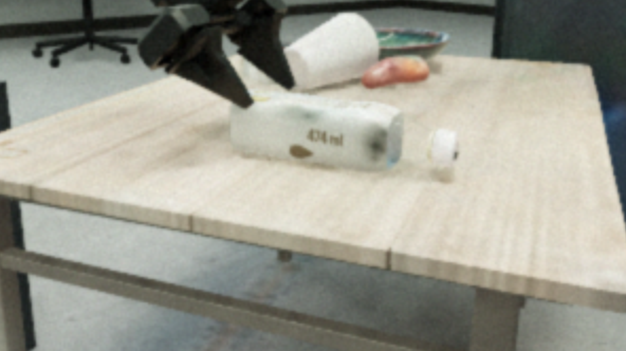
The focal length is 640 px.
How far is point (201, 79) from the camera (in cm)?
56.9
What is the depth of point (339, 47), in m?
0.880
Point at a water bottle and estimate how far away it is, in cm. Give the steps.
Position in the image: (322, 121)
Edges: (228, 121), (433, 144)
Span in the image = √((433 − 228)² + (144 − 121)²) = 206 px
Physical span ≈ 19.0 cm
Depth = focal length × physical span / span in the image = 640 × 19.0 / 206 = 59.0 cm
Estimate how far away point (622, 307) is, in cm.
37.2
